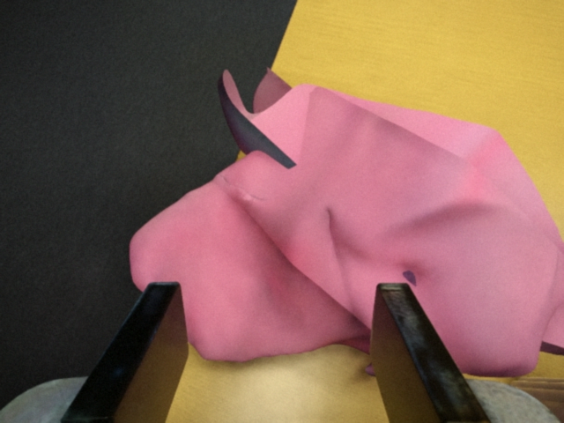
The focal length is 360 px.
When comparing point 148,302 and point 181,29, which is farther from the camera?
point 181,29

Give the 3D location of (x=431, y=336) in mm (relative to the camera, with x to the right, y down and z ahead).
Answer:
(27, 22, 66)

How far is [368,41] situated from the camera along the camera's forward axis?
317mm

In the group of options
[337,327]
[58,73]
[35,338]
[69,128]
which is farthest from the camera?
[58,73]

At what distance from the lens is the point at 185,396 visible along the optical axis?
0.733 feet

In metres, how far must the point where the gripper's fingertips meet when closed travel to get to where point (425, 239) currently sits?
0.09

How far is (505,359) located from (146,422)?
5.62 inches

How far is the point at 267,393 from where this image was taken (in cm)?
22.2

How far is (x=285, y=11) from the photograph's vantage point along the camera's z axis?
1.33m

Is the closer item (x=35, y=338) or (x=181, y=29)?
(x=35, y=338)

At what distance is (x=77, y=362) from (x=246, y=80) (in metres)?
0.96

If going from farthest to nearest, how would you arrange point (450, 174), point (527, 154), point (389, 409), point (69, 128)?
point (69, 128), point (527, 154), point (450, 174), point (389, 409)

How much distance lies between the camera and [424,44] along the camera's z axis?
0.31m

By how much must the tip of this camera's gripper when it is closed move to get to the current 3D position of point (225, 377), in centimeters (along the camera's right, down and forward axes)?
(-3.4, 7.8, 13.6)

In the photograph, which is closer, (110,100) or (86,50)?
(110,100)

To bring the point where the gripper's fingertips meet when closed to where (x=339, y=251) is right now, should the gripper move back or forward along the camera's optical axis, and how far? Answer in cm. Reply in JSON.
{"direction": "forward", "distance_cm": 7.7}

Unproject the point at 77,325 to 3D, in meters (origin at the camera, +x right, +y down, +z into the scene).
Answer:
(-0.541, 0.301, 0.961)

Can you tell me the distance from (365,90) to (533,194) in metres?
0.16

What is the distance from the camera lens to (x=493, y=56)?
1.004 feet

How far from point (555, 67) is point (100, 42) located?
1430 mm

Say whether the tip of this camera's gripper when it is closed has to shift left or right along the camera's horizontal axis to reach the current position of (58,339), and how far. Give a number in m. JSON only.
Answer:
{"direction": "left", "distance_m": 0.582}

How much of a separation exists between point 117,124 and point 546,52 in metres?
1.17

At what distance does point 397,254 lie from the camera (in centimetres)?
15.8

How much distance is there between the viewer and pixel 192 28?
1.32 metres

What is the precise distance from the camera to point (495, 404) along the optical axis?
5.6cm

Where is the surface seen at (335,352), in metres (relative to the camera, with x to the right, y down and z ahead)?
(0.034, 0.088, 0.229)

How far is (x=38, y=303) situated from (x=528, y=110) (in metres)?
1.15
